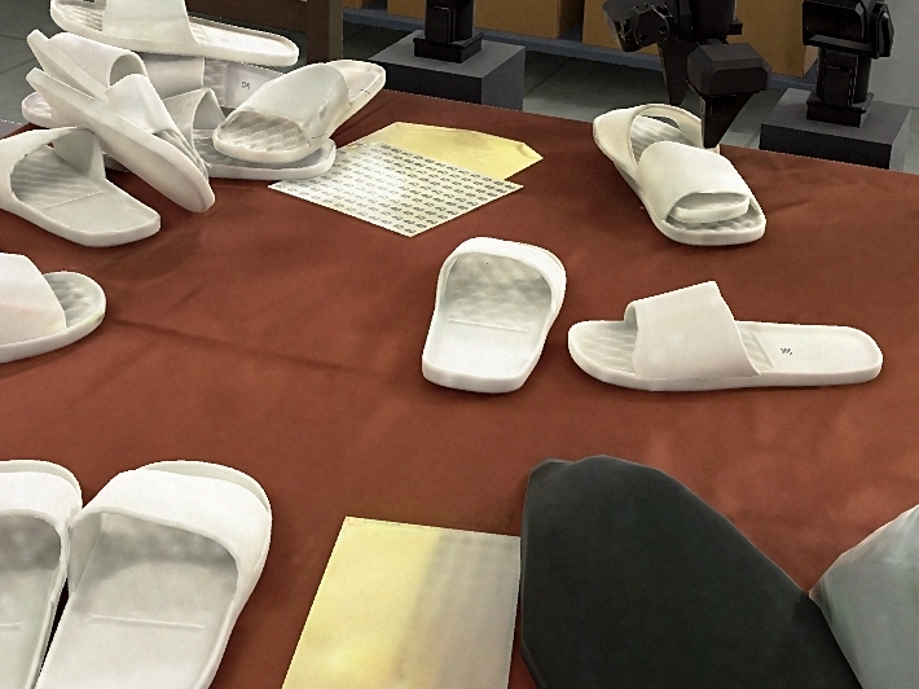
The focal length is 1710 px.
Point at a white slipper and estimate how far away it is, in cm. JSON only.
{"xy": [687, 346], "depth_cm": 123.1}
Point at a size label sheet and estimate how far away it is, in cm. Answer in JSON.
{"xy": [403, 187], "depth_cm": 157.4}
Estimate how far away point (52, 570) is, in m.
0.97
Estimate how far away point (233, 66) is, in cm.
172.2
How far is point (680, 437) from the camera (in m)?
1.18
